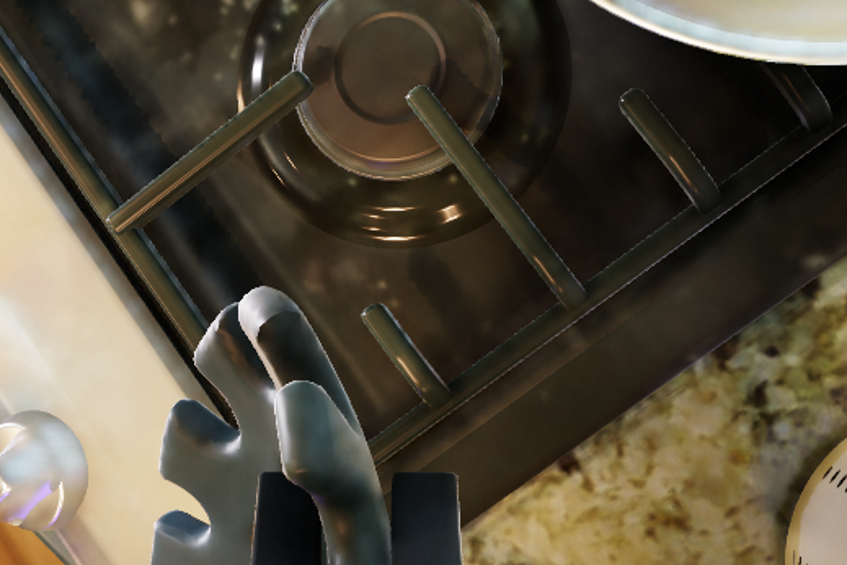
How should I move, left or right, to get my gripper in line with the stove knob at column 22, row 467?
left
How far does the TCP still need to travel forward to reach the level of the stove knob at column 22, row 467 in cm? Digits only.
27.5
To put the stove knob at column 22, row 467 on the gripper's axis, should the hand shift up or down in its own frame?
down
